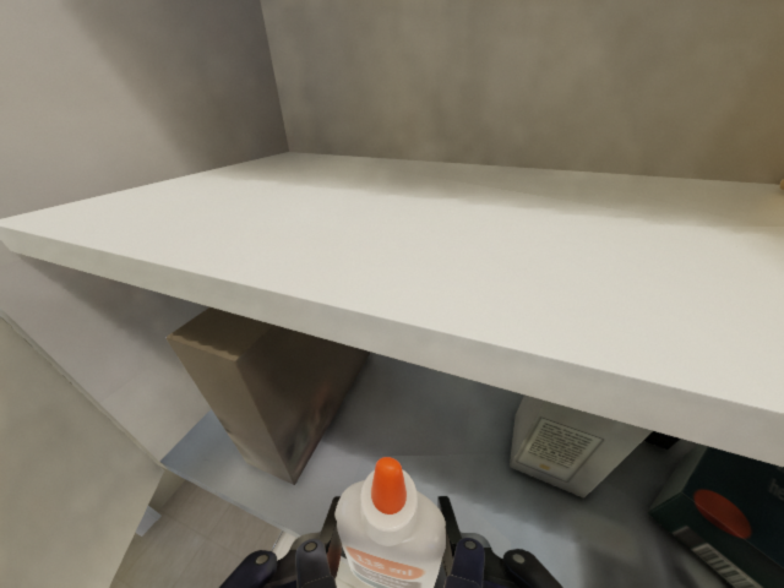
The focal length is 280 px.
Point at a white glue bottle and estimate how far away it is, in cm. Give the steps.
Pixel: (415, 532)
Opposite edges: (337, 528), (445, 528)
Size in the image = 445 - 337 = 108 px
True size ≈ 5.3 cm
Distance from the camera = focal length × true size / size in the image = 280 × 5.3 / 108 = 13.7 cm
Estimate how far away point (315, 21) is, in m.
0.264
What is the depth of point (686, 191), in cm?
19.9
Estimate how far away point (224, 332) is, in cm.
17.3
